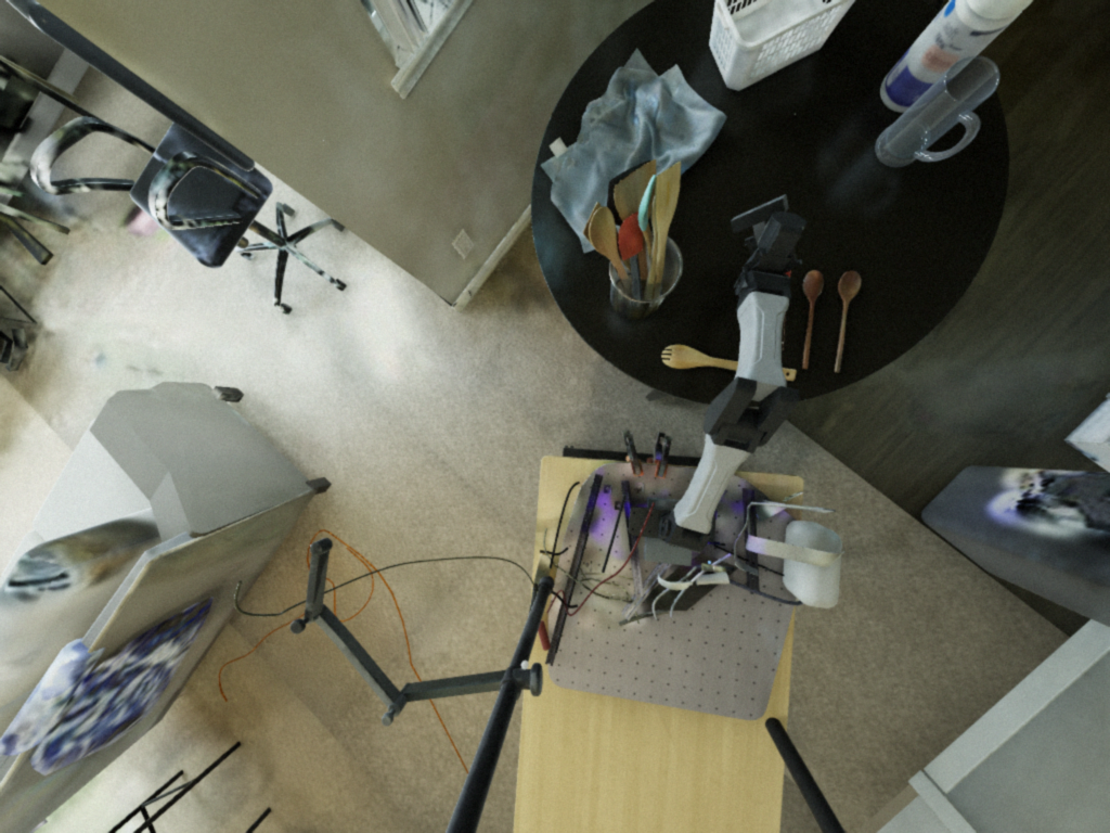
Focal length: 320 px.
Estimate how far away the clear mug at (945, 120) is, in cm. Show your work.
Real size ≈ 13.1 cm
Opposite edges: (921, 95), (968, 144)
Size in the image = √((968 − 921)² + (144 − 95)²) = 68 px
Distance from the camera = focal length × real size ÷ size in the image = 320 × 13.1 ÷ 68 = 61.6 cm
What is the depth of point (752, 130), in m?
0.775
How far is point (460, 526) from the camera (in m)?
1.678
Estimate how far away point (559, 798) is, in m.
0.870
